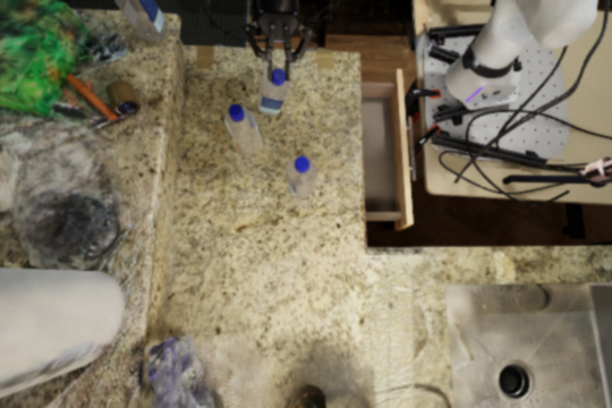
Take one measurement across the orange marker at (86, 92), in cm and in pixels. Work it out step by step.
Real span ≈ 14.4 cm
Edge pixels: (67, 74), (114, 118)
Span in the image = √((114 - 67)² + (118 - 74)²) = 64 px
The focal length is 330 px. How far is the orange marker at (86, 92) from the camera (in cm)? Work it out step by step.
Distance = focal length × real span / span in the image = 330 × 14.4 / 64 = 74.2 cm
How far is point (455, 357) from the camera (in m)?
0.925
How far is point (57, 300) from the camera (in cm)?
48.1
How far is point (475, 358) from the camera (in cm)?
93.1
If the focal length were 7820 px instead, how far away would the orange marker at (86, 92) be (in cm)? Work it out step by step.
Distance = focal length × real span / span in the image = 7820 × 14.4 / 64 = 1759.5 cm
